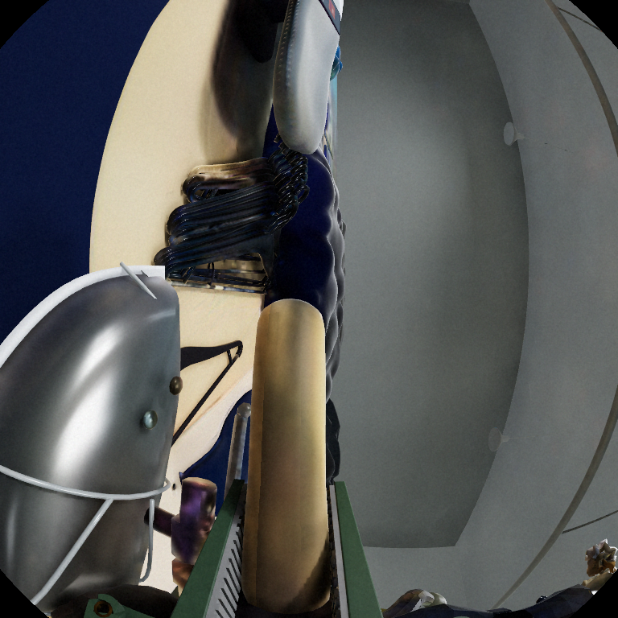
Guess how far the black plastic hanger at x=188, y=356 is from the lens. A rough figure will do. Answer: I'd say 35 centimeters.
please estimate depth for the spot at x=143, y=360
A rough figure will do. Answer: 11 centimeters.
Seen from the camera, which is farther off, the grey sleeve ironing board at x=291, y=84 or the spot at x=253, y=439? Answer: Looks like the grey sleeve ironing board at x=291, y=84.
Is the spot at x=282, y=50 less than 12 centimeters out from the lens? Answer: no
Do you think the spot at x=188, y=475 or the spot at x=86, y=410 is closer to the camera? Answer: The closer one is the spot at x=86, y=410.
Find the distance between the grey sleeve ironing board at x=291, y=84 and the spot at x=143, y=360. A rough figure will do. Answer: About 38 centimeters.
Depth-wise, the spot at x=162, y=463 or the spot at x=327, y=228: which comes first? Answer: The spot at x=162, y=463, it seems.
